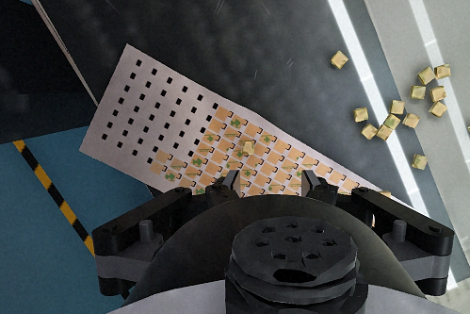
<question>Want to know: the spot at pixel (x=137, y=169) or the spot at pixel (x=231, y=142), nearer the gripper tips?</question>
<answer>the spot at pixel (x=231, y=142)</answer>
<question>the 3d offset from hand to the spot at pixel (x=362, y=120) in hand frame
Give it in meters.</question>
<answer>0.080 metres to the right, 0.037 metres up, 0.073 metres forward</answer>
